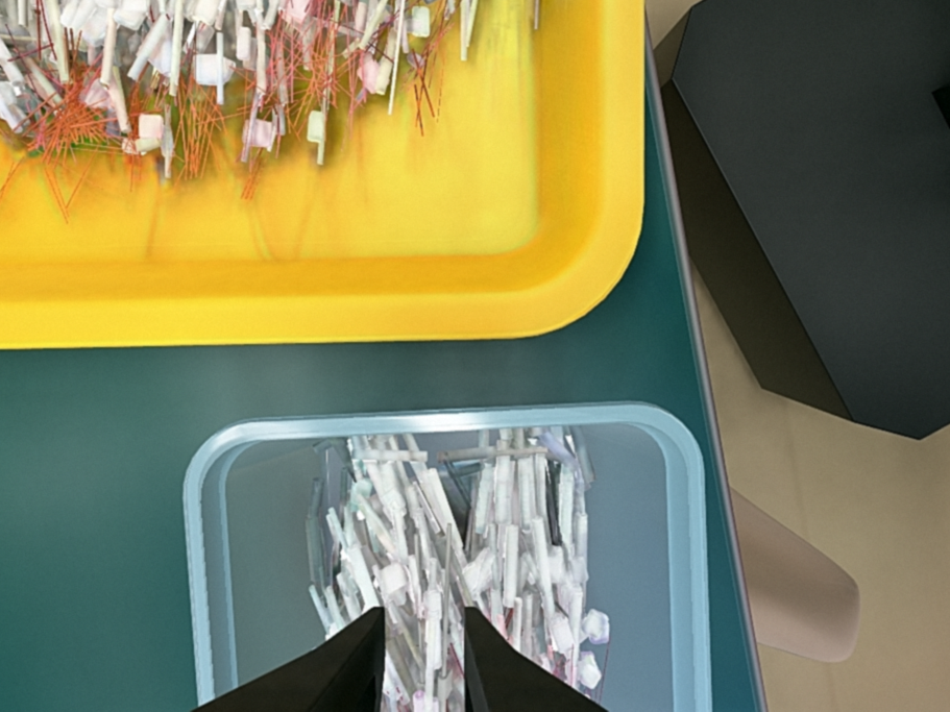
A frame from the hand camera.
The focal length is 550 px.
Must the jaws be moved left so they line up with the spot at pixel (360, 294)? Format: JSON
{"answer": true}
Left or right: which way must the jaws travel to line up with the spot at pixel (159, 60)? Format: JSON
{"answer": "left"}
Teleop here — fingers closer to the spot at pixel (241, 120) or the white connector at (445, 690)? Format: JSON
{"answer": "white connector at (445, 690)"}
